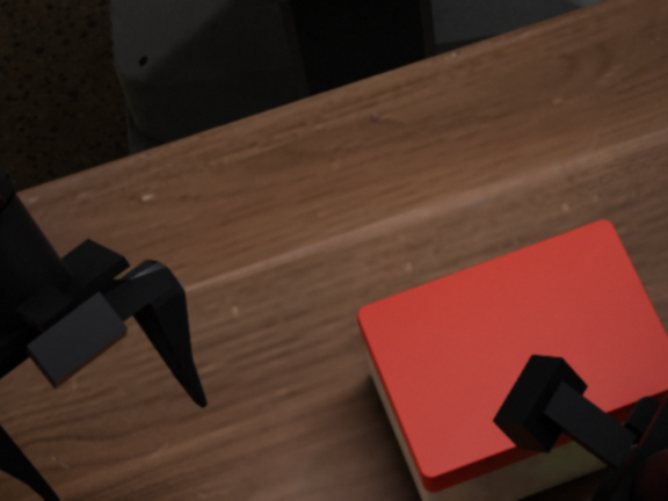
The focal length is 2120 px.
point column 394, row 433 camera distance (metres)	1.26
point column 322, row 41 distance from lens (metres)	1.75
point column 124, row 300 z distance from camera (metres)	1.07
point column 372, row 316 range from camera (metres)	1.21
